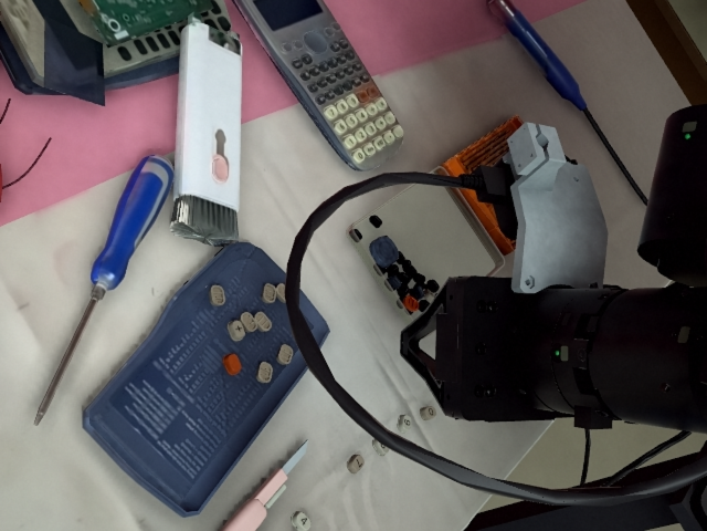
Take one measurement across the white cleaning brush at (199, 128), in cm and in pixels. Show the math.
True span ~ 3.9 cm
Edges: (175, 128), (240, 130)
Span in the image = sqrt((240 - 175)**2 + (130 - 128)**2) = 65 px
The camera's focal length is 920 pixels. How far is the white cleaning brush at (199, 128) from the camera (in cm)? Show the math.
Depth = focal length * true span / span in the image = 920 * 3.9 / 65 = 55.2 cm
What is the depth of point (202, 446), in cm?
46.8
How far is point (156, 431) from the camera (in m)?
0.455
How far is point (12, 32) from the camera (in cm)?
48.0
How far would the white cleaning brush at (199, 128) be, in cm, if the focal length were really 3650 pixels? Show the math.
Depth = focal length * true span / span in the image = 3650 * 3.9 / 65 = 219.0 cm
